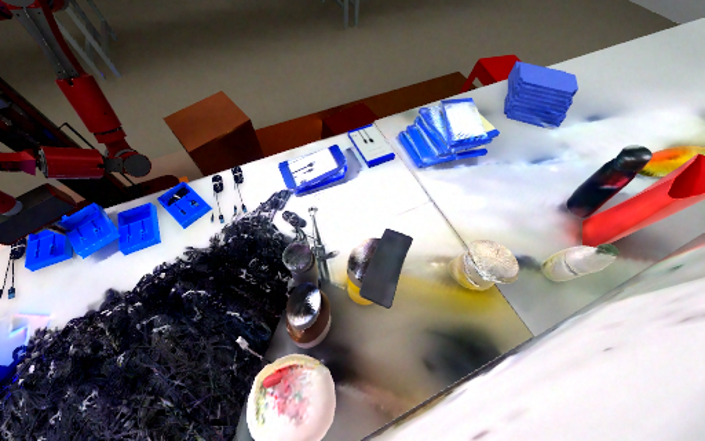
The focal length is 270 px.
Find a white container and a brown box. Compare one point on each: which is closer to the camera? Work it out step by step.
White container: at (302, 404), depth ≈ 46.7 cm
Brown box: at (218, 145), depth ≈ 130.8 cm
Compare the depths: 46.7 < 130.8
Answer: white container
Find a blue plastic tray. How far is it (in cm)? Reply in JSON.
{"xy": [98, 229], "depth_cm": 75.3}
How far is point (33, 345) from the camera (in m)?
0.635
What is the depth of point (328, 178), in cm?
88.9
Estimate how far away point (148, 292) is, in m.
0.614
